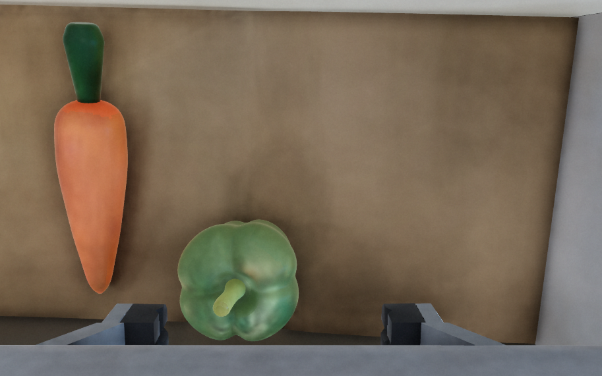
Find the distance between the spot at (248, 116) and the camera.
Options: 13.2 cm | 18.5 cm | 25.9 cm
25.9 cm
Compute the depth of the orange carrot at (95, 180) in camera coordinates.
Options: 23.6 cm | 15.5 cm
23.6 cm
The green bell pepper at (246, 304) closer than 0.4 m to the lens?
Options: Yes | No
Yes
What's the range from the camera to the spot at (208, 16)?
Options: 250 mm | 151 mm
250 mm
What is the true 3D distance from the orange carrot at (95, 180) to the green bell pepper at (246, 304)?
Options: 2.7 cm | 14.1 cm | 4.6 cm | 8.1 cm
8.1 cm
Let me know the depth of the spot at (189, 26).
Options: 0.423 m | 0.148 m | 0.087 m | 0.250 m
0.250 m
